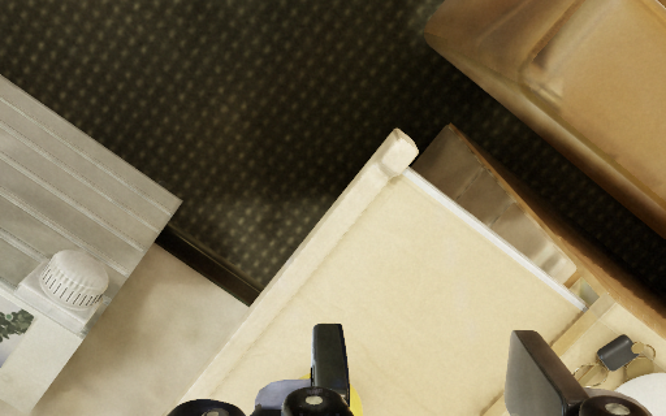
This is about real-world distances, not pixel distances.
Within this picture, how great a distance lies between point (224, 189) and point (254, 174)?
0.216 feet

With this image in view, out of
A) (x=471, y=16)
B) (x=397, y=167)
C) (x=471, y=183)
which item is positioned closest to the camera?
(x=397, y=167)

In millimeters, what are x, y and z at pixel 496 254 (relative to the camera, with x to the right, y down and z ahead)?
(134, 38, 525)

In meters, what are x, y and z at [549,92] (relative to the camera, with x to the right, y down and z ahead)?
(0.164, -0.087, 0.485)

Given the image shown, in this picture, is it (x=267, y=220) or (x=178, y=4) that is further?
(x=267, y=220)

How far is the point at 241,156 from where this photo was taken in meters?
1.219

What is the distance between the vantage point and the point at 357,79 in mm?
1174

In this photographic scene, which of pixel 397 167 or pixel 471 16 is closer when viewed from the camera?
pixel 397 167

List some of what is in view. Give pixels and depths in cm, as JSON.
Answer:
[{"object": "keys", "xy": [615, 354], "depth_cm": 49.7}]

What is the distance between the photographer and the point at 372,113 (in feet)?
3.916

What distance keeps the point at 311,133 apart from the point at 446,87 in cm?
26.5

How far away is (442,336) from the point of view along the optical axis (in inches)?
21.63

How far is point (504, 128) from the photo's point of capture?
47.35 inches

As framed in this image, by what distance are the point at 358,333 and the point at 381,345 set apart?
2.3cm

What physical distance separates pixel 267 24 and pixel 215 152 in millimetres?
259

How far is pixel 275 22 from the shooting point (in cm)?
114.1

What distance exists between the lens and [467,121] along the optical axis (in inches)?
47.19

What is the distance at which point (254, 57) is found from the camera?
1161 millimetres
